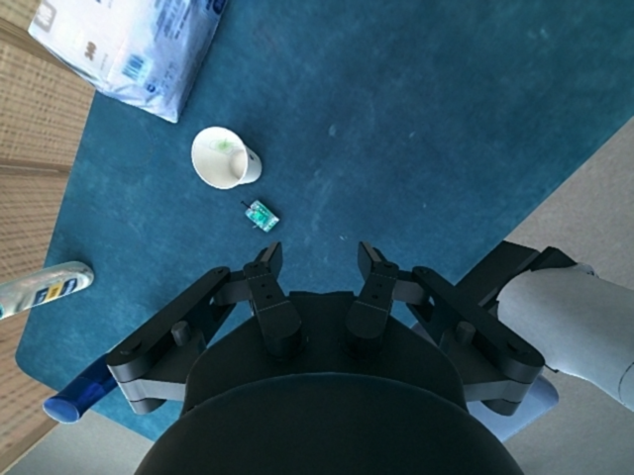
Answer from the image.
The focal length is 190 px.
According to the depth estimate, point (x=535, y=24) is 9.7 inches from the camera.
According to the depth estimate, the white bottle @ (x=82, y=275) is 14.4 inches from the camera.
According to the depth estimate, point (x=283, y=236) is 13.4 inches from the camera.
